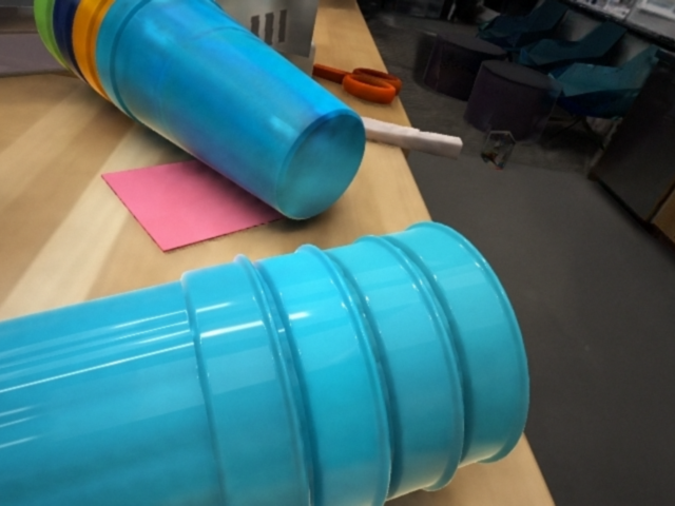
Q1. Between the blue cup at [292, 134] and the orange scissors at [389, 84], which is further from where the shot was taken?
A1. The orange scissors.

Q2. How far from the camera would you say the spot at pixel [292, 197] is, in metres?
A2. 0.229 meters.

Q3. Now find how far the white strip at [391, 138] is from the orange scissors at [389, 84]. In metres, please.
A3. 0.118 meters.

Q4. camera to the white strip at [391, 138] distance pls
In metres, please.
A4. 0.374 meters.

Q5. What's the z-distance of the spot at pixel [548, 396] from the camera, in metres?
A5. 1.475 meters.

